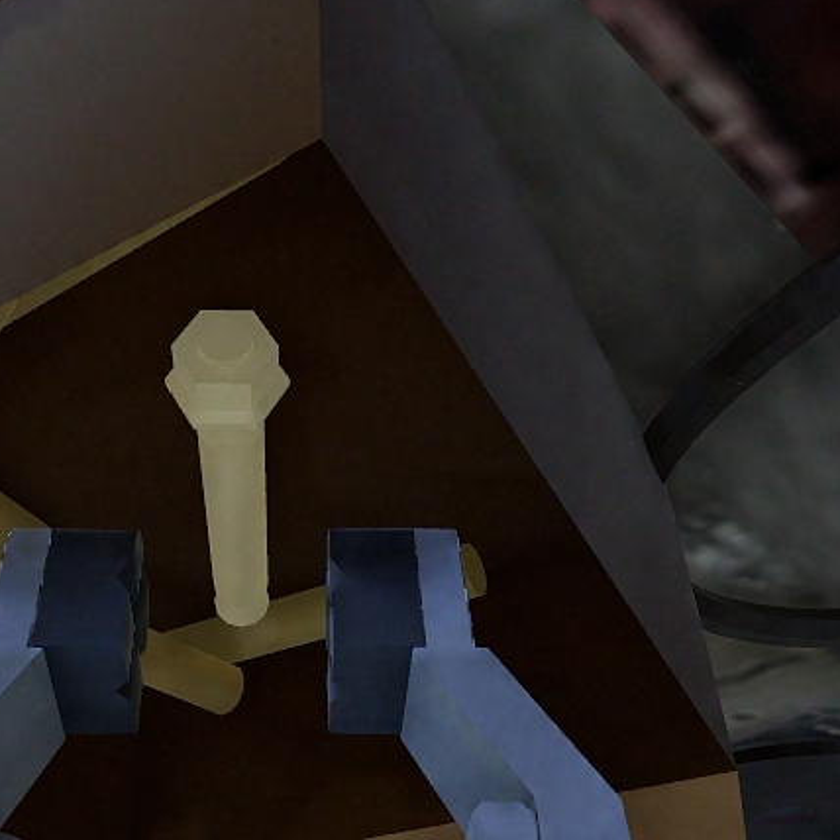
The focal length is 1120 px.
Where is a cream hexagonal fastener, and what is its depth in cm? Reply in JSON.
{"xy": [226, 407], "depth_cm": 12.2}
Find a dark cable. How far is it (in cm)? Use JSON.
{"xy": [746, 360], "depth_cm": 13.7}
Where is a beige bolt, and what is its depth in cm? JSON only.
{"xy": [236, 521], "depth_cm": 14.4}
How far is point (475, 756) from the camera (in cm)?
11.0
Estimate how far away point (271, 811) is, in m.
0.170
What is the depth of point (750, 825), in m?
0.287
